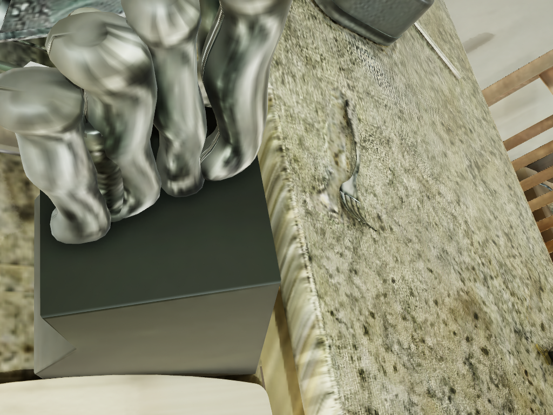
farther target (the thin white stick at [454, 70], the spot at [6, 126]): the thin white stick at [454, 70]
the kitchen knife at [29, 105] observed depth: 0.176 metres
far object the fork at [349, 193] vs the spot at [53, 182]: the fork at [349, 193]
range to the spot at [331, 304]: 0.448 metres
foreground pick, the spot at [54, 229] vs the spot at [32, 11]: the spot at [54, 229]
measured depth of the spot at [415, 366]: 0.482 metres
